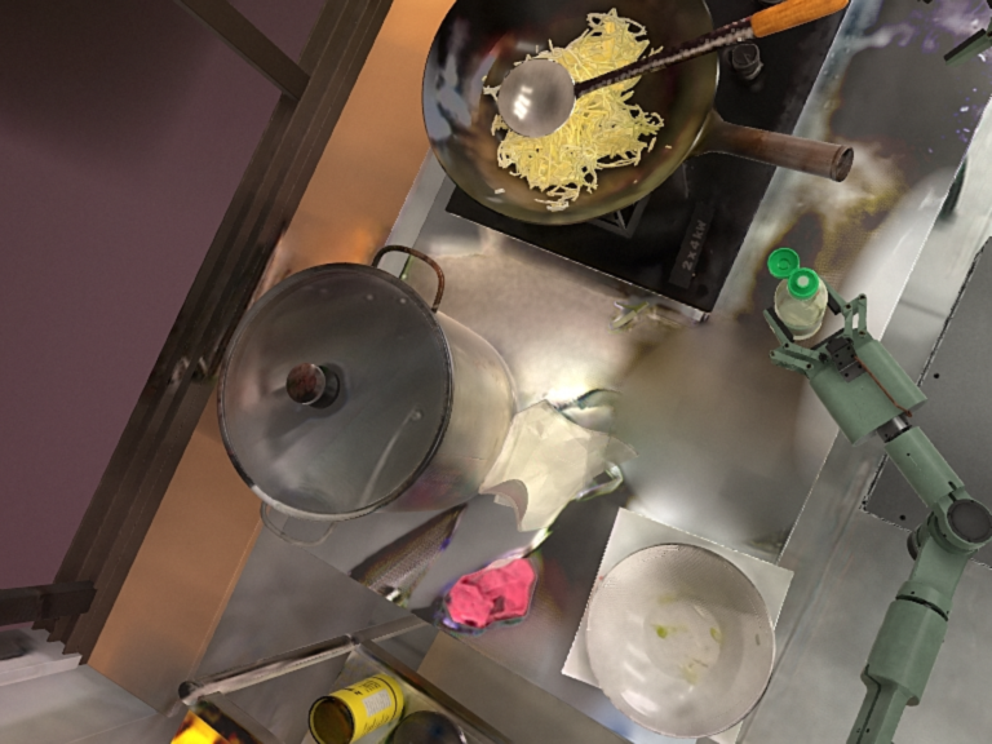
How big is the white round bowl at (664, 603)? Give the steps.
Physical size ≈ 24.5 cm
Edge pixels: (680, 542), (680, 738)
Size in the image = 738 - 542 = 196 px
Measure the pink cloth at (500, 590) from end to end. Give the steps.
Physical size ≈ 14.2 cm
Edge pixels: (447, 607), (537, 579)
Size in the image = sqrt((537 - 447)^2 + (607 - 579)^2) = 94 px
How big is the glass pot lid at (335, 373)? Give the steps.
Physical size ≈ 31.5 cm
Edge pixels: (335, 262), (335, 523)
Size in the image = 523 - 262 = 261 px
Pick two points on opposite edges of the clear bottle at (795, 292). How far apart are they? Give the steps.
Physical size ≈ 5.8 cm
Edge pixels: (775, 296), (826, 288)
Size in the image = sqrt((826 - 775)^2 + (296 - 288)^2) = 52 px
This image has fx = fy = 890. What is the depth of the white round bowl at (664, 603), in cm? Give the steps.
Distance = focal length * physical size / size in the image = 890 * 24.5 / 196 = 111.2 cm
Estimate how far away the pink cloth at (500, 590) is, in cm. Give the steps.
Distance = focal length * physical size / size in the image = 890 * 14.2 / 94 = 134.4 cm
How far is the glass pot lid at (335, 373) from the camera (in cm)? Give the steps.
Distance = focal length * physical size / size in the image = 890 * 31.5 / 261 = 107.4 cm
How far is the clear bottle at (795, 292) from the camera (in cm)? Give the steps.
Distance = focal length * physical size / size in the image = 890 * 5.8 / 52 = 99.3 cm
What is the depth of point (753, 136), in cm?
99.1
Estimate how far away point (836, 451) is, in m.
1.933
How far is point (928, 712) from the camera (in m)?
1.811
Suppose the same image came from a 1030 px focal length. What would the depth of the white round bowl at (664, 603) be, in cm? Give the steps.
Distance = focal length * physical size / size in the image = 1030 * 24.5 / 196 = 128.8 cm
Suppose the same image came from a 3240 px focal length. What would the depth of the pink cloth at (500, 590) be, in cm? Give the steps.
Distance = focal length * physical size / size in the image = 3240 * 14.2 / 94 = 489.4 cm
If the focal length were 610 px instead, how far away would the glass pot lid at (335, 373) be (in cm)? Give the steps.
Distance = focal length * physical size / size in the image = 610 * 31.5 / 261 = 73.6 cm
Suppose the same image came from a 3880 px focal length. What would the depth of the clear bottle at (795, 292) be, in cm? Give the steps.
Distance = focal length * physical size / size in the image = 3880 * 5.8 / 52 = 432.8 cm
